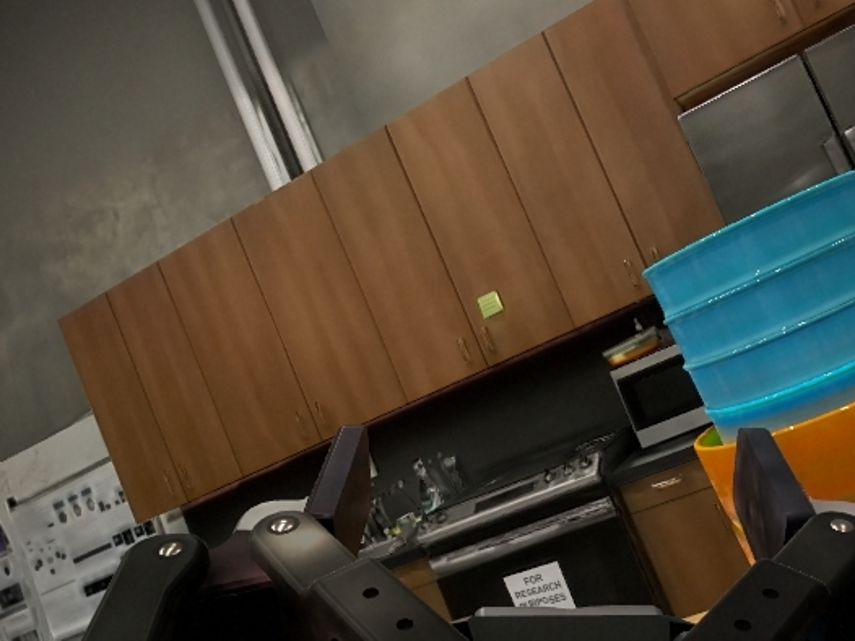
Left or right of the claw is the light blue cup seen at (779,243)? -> Right.
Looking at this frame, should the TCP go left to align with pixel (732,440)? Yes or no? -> No.
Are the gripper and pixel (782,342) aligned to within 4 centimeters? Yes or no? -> No.
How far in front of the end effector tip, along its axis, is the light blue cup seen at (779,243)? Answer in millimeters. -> 39 millimeters.
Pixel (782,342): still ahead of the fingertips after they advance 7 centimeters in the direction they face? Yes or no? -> No.
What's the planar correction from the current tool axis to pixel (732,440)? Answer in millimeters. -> 56 millimeters to the right, 23 millimeters down.
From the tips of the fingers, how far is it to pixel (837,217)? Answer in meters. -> 0.101 meters.
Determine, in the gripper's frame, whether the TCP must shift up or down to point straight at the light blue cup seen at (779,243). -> Up.
